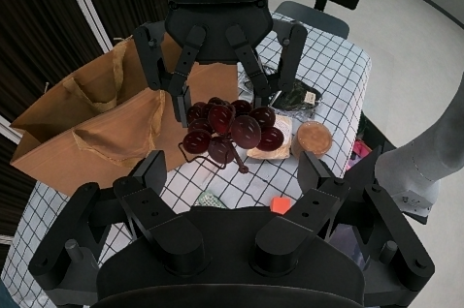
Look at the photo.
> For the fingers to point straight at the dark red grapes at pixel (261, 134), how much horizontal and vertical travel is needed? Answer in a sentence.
In the plane normal to the approach direction, the tool must move to align with the dark red grapes at pixel (261, 134) by 2.1 cm right and 1.1 cm up.
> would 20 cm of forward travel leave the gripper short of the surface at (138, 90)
Yes.
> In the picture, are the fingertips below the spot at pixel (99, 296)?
No.
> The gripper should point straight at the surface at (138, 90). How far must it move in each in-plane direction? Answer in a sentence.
Aligning the claw with the surface at (138, 90) in the gripper's own frame takes 19.0 cm left and 1.3 cm up.
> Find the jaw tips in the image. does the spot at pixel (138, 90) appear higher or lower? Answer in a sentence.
In the image, the spot at pixel (138, 90) appears higher than the jaw tips.
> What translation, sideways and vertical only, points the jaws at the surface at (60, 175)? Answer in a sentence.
Lining the jaws up with the surface at (60, 175) requires a translation of 30.9 cm left and 9.4 cm down.
